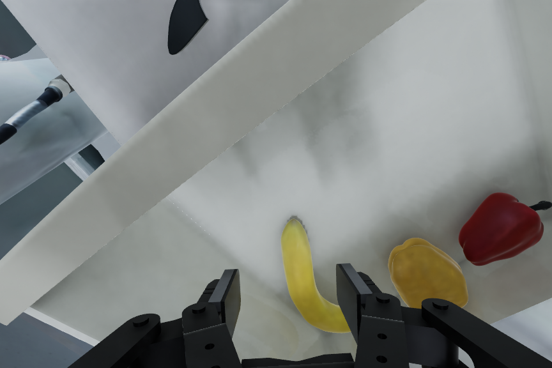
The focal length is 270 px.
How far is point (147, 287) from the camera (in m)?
0.198
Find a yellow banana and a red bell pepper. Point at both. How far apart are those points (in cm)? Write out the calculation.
Yellow banana: at (295, 262), depth: about 28.7 cm
Red bell pepper: at (505, 223), depth: about 26.9 cm
Offset in the image plane: about 21.0 cm
Depth offset = 28.7 - 26.9 = 1.8 cm
Distance = sqrt(offset in the image plane^2 + depth offset^2) = sqrt(21.0^2 + 1.8^2) = 21.1 cm
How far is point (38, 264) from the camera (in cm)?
12.5
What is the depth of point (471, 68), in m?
0.240
